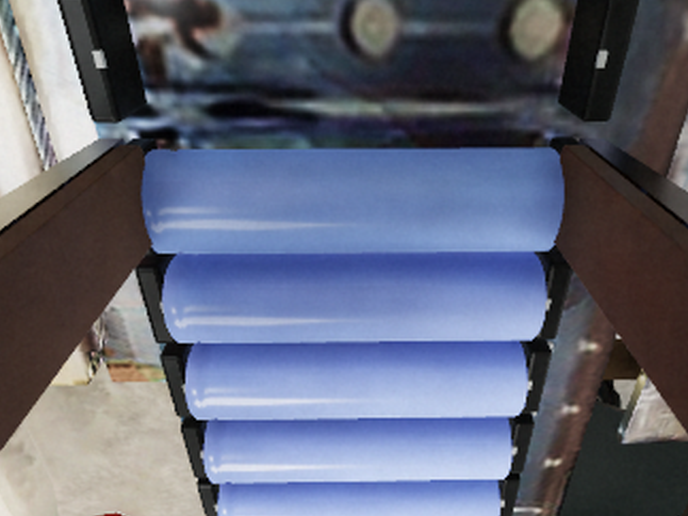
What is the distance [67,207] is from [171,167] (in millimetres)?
23

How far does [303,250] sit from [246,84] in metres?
0.03

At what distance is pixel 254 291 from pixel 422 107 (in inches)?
1.70

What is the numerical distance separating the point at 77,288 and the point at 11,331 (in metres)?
0.01

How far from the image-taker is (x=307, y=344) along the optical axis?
4.05 inches

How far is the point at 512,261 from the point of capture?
0.09 m

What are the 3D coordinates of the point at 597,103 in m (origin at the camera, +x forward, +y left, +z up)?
(0.075, -0.038, 0.023)

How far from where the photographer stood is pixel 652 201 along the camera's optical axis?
0.06m

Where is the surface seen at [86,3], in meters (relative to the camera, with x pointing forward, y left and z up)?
(0.072, 0.034, 0.034)

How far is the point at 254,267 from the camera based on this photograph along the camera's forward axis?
9.1cm

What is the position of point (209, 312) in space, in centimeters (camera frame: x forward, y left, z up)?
(8.9, 2.3, -1.0)

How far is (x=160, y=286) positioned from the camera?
3.70 inches

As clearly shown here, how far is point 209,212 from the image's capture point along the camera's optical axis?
0.262 feet

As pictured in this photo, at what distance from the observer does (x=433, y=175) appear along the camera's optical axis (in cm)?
7.9

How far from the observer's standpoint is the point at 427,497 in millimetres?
117

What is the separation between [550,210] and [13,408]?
0.239 ft

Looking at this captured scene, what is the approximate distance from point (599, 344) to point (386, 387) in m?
0.05

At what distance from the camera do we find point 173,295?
0.09m
